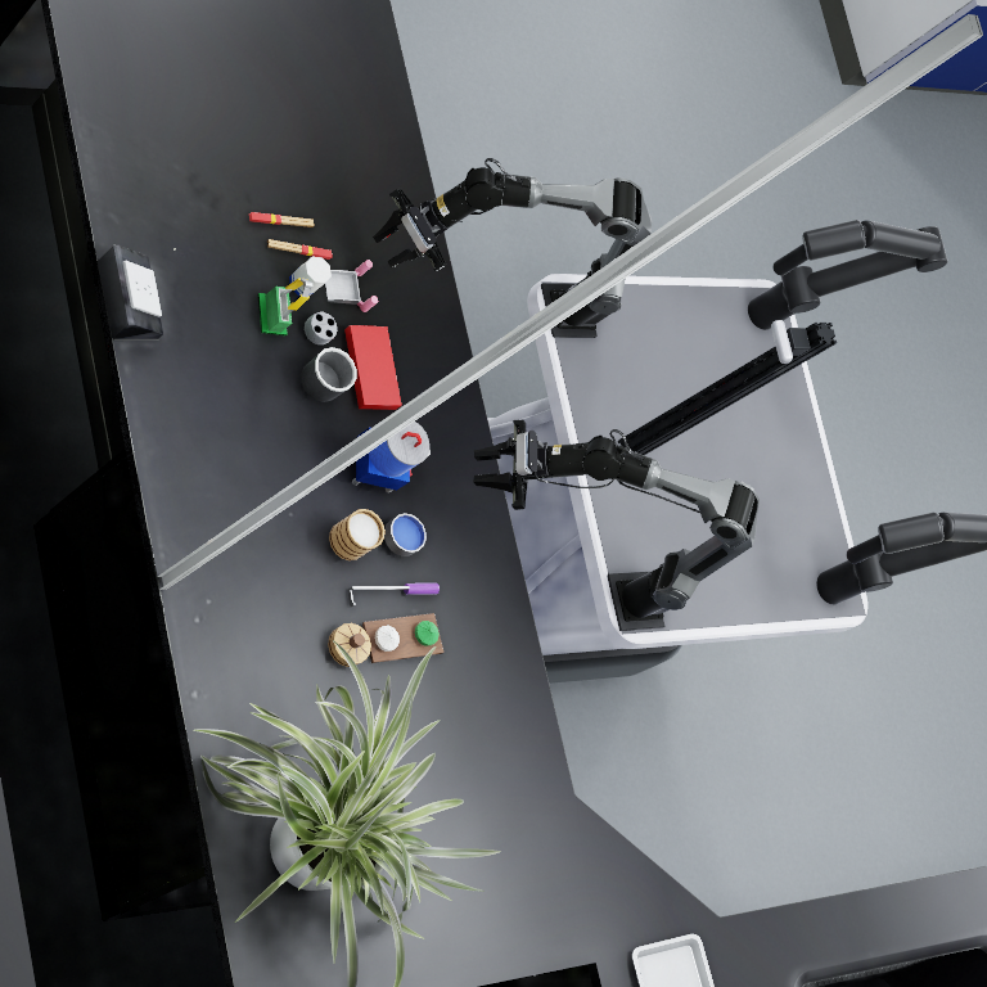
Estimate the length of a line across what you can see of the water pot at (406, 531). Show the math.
Real size ≈ 8.0 cm
Endpoints: (404, 514), (404, 556)
Apparent size = 556 - 514 = 42 px
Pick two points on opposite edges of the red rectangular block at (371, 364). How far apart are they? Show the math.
Real size ≈ 15.9 cm
Endpoints: (365, 326), (380, 409)
Apparent size = √((380 - 365)² + (409 - 326)²) = 84 px
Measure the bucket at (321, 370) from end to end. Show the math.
Real size ≈ 10.0 cm
Endpoints: (306, 391), (350, 358)
Apparent size = √((350 - 306)² + (391 - 358)²) = 55 px
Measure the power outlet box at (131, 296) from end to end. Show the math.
Real size ≈ 16.3 cm
Endpoints: (122, 246), (139, 340)
Apparent size = √((139 - 122)² + (340 - 246)²) = 96 px
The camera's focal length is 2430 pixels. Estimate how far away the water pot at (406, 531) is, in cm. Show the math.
Depth = focal length × real size / apparent size = 2430 × 8.0 / 42 = 462.9 cm
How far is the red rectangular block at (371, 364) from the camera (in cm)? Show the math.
Depth = focal length × real size / apparent size = 2430 × 15.9 / 84 = 460.0 cm
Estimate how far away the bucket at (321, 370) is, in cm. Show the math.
Depth = focal length × real size / apparent size = 2430 × 10.0 / 55 = 441.8 cm
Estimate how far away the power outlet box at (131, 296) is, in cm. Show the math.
Depth = focal length × real size / apparent size = 2430 × 16.3 / 96 = 412.6 cm
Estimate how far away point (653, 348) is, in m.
4.861
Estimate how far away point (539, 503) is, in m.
4.880
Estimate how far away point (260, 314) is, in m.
4.368
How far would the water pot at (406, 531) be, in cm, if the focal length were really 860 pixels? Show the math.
Depth = focal length × real size / apparent size = 860 × 8.0 / 42 = 163.8 cm
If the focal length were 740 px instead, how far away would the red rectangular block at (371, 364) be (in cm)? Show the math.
Depth = focal length × real size / apparent size = 740 × 15.9 / 84 = 140.1 cm
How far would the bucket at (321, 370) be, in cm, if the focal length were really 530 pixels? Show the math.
Depth = focal length × real size / apparent size = 530 × 10.0 / 55 = 96.4 cm
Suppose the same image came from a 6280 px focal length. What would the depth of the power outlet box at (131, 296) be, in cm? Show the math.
Depth = focal length × real size / apparent size = 6280 × 16.3 / 96 = 1066.3 cm
